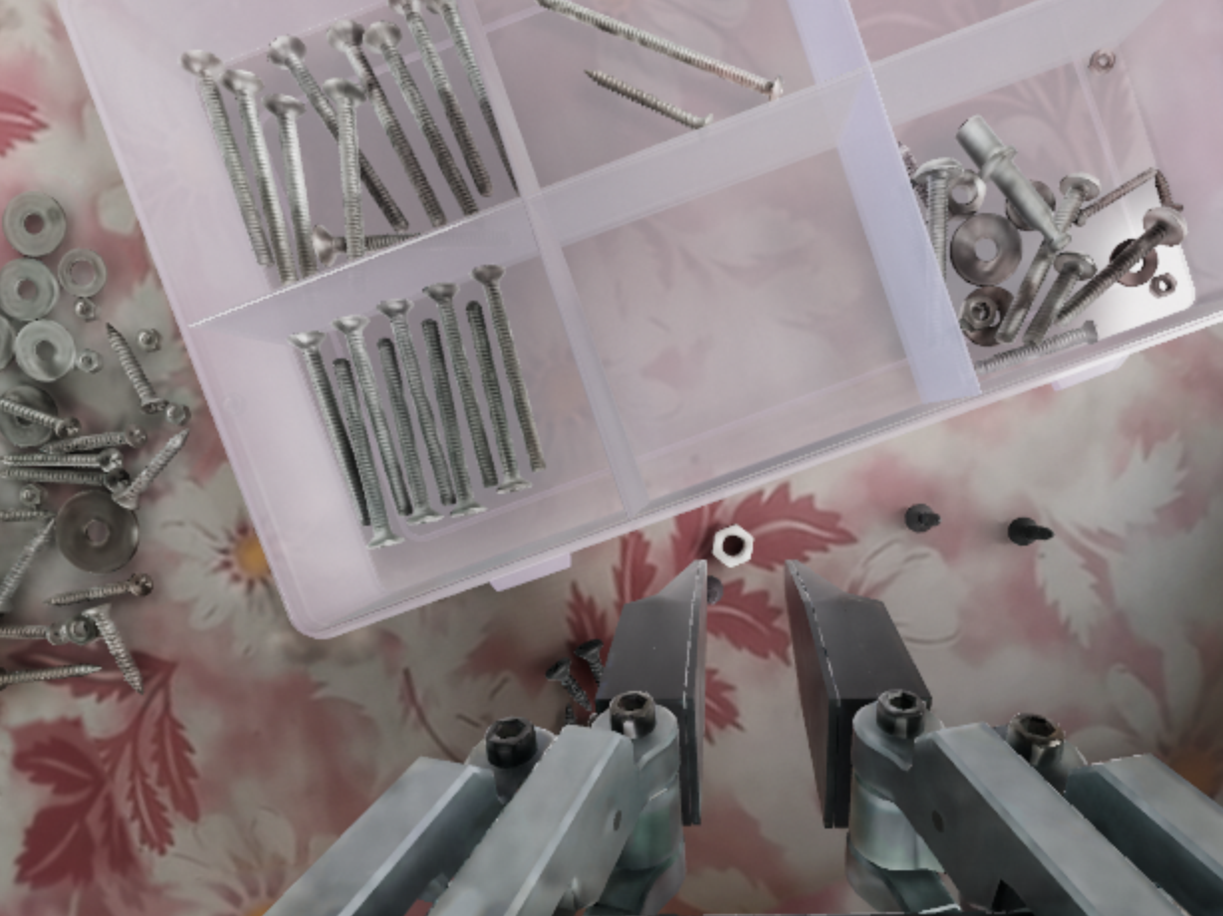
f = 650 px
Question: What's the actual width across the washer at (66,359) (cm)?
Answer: 1.7 cm

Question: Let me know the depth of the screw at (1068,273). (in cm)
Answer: 16.4 cm

